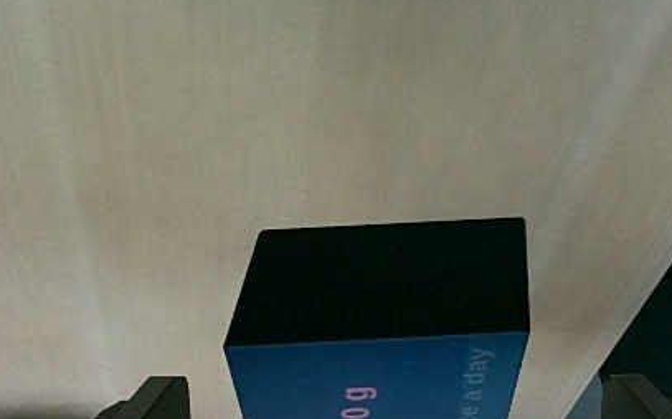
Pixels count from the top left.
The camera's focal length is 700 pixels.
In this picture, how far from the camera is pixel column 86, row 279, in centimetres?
31 cm or so.

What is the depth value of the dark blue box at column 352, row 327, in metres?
It's about 0.12 m away.

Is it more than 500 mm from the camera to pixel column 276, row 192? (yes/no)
no

